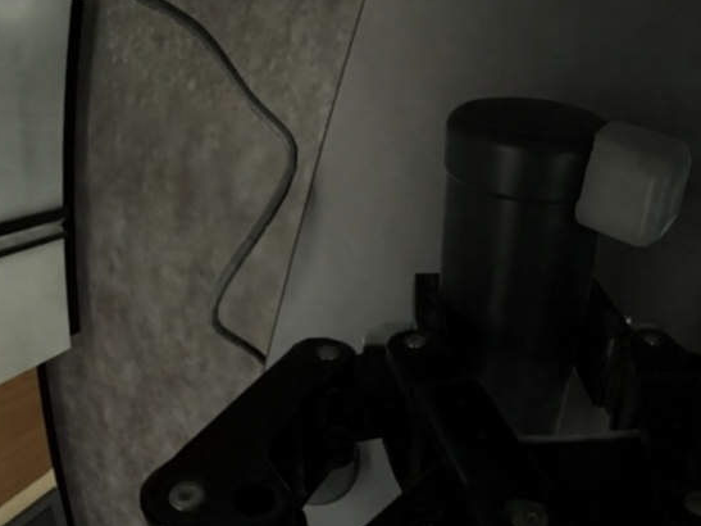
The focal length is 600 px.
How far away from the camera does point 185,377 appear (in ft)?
4.672

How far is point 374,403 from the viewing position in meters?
0.123

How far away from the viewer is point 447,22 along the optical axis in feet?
0.635

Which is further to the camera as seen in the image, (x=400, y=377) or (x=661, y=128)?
(x=661, y=128)

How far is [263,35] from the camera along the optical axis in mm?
1114

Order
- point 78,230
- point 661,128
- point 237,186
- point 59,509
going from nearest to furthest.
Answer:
point 661,128 < point 237,186 < point 78,230 < point 59,509

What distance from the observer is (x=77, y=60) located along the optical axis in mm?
1279

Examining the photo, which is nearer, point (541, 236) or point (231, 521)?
point (231, 521)

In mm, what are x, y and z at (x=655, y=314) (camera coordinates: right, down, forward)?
(107, 21, 194)

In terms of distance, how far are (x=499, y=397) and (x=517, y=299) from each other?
3.0cm

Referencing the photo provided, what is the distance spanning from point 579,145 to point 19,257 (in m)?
1.333

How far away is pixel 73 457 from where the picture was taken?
1.705 metres

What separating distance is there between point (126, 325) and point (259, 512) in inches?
58.10

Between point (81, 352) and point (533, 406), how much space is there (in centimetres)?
161.6

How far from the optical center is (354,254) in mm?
228

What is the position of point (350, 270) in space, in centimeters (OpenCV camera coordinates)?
(0.0, 0.3, 23.0)

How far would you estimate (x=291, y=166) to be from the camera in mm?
217
